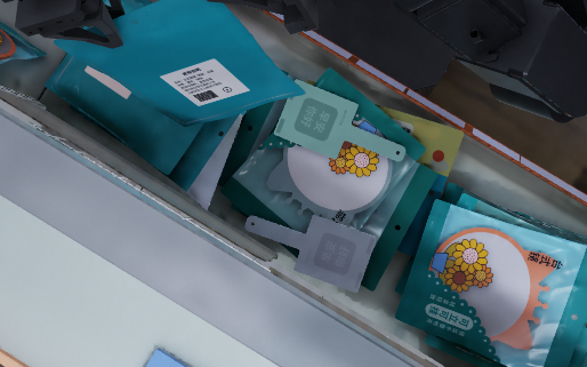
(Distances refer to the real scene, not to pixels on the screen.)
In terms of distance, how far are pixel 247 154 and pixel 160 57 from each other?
280 mm

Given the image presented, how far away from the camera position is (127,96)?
98.8cm

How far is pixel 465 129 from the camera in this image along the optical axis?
1016 mm

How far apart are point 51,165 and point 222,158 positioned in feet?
1.09

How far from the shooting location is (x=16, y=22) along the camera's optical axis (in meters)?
0.64

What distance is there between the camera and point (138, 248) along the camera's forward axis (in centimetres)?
66.8

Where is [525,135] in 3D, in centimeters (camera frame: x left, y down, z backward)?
(-63.3, -13.1, -193.2)

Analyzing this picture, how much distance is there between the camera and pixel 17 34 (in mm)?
1065

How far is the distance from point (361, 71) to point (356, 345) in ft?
1.61

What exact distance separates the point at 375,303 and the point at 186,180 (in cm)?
32.0

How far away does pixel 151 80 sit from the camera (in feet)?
2.65

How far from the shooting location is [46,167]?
2.207 ft

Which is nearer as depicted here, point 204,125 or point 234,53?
point 234,53

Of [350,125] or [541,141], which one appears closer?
[350,125]

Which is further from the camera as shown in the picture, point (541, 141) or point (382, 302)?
point (541, 141)

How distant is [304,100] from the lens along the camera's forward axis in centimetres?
96.9

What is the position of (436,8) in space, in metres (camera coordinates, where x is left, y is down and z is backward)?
(-0.137, -0.167, -0.680)

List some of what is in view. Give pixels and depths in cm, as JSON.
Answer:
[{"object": "teal packet", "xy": [166, 66], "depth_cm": 78.4}, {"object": "mint green square tag", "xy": [327, 112], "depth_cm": 96.7}, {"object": "pale paddle", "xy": [327, 261], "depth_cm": 97.1}]
